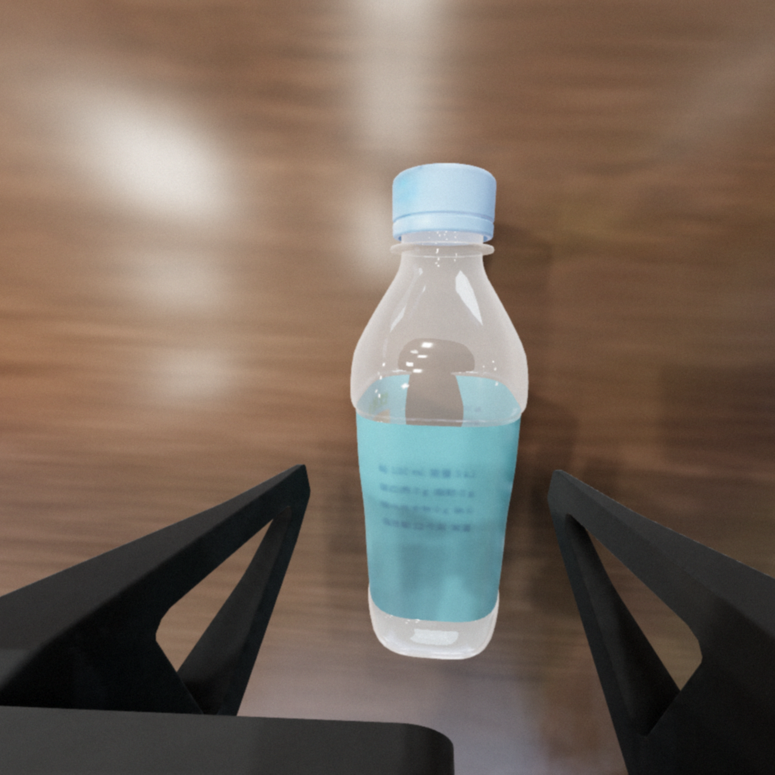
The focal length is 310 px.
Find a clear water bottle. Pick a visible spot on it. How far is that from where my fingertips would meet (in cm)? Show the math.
Where the fingertips would meet: pixel (428, 483), depth: about 11.4 cm
Clear water bottle: pixel (448, 451), depth: about 8.8 cm
Ahead = object depth - fingertip depth = 8.8 - 11.4 = -2.6 cm
Right of the fingertips: about 0.5 cm
Down from the fingertips: about -1.6 cm
Straight-line distance = sqrt(ahead^2 + right^2 + down^2) = sqrt((-2.6)^2 + 0.5^2 + (-1.6)^2) = 3.1 cm
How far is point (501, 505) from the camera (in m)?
0.10
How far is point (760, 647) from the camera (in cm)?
4.3
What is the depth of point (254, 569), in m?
0.09
